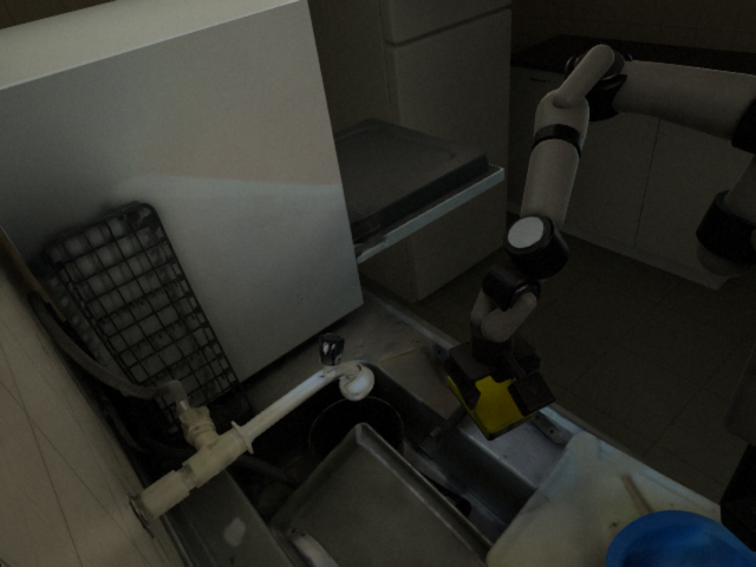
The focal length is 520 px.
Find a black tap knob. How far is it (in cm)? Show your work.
Location: (330, 352)
Edges: (331, 333), (331, 365)
Size in pixels = 365 − 333 = 32 px
True size ≈ 3.7 cm
Distance from the camera = focal length × true size / size in pixels = 520 × 3.7 / 32 = 60.1 cm
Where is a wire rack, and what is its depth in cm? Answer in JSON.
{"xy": [149, 219], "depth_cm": 73.3}
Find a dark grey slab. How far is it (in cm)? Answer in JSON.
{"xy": [421, 176], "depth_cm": 119.9}
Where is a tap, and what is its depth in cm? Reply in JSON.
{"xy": [226, 445], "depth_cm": 55.0}
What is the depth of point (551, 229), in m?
0.61
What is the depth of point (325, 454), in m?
1.03
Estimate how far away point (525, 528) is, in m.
0.72
